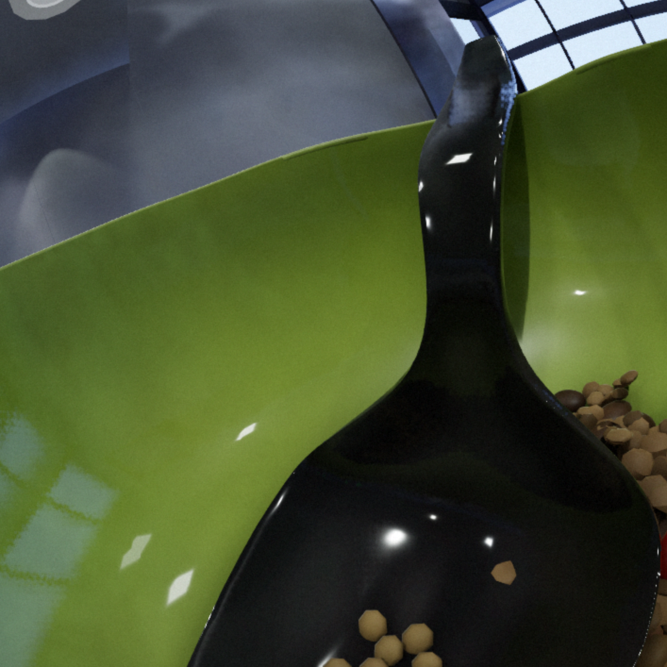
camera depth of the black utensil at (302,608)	4.2 centimetres
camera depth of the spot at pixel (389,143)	9.8 centimetres
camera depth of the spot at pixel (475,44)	10.5 centimetres
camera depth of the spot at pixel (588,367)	7.5 centimetres
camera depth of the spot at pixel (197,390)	8.4 centimetres
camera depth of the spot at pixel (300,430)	8.7 centimetres
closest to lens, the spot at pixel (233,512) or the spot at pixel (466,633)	The spot at pixel (466,633)
